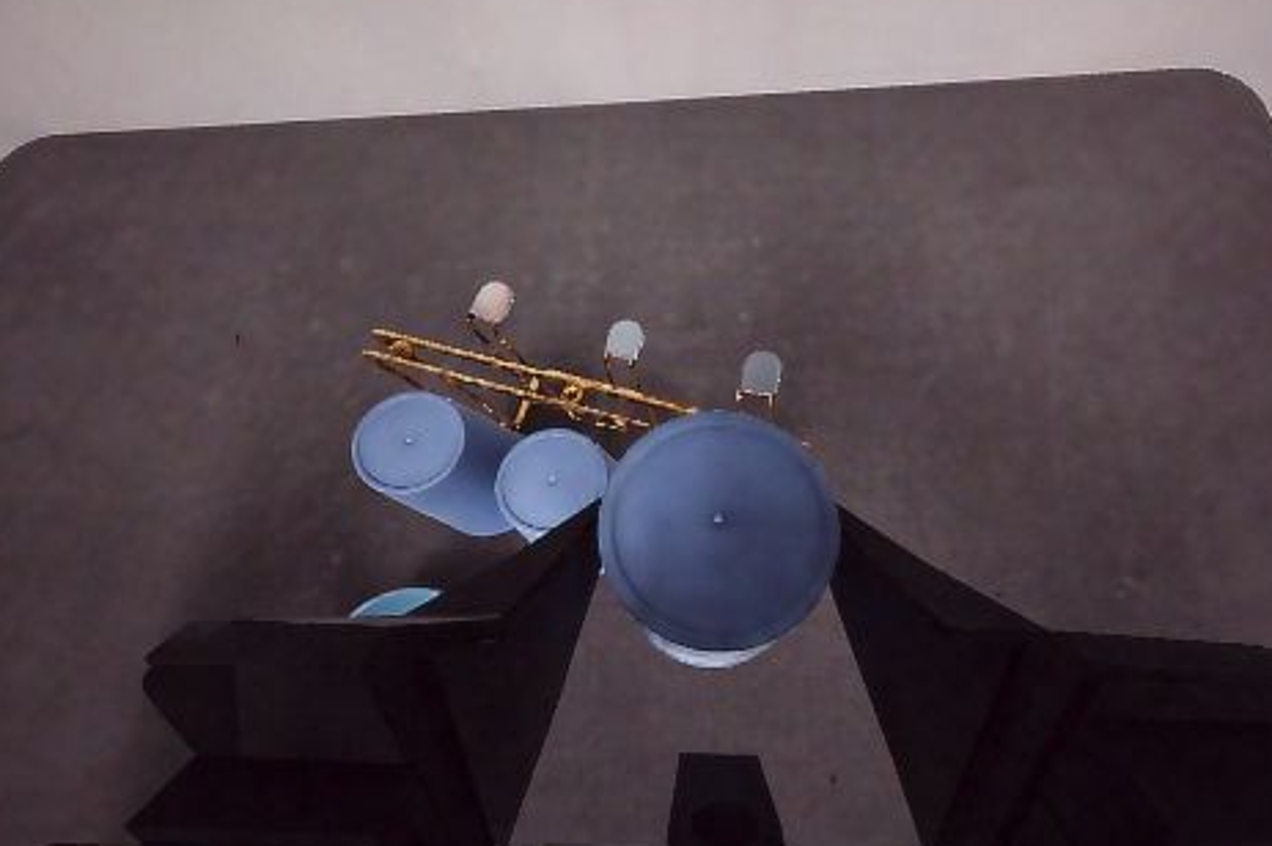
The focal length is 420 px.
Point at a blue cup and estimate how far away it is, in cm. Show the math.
Location: (674, 509)
Edge pixels: (630, 447), (803, 620)
Span in the image = √((803 − 630)² + (620 − 447)²) = 245 px
Actual span ≈ 5.5 cm
Depth = focal length × actual span ÷ span in the image = 420 × 5.5 ÷ 245 = 9.4 cm
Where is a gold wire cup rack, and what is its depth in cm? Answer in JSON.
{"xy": [627, 336], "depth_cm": 23.4}
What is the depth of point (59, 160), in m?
0.485
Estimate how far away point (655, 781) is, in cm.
30.1
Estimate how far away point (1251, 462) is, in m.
0.346
